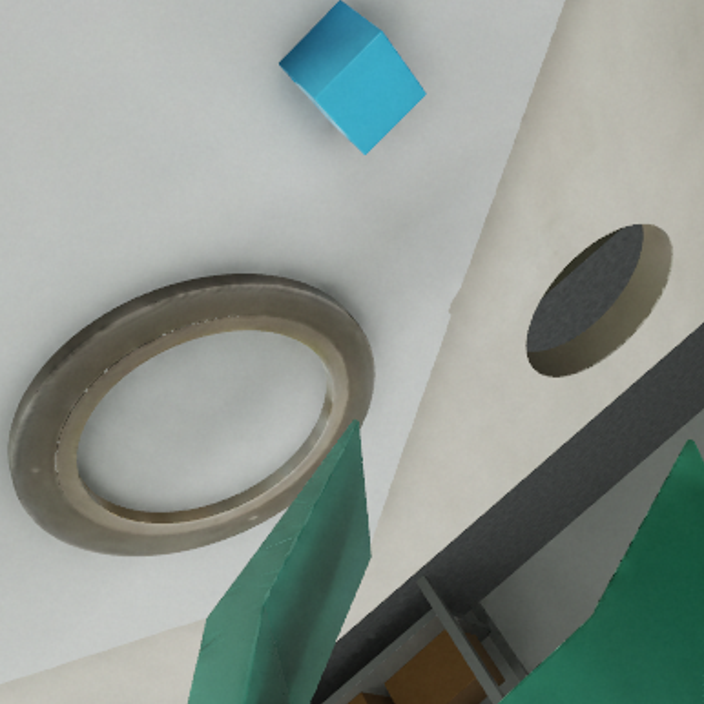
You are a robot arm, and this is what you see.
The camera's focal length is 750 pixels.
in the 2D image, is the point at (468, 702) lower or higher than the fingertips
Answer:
lower
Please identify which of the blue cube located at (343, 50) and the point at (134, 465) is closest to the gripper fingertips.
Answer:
blue cube located at (343, 50)
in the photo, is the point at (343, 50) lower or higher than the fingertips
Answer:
higher
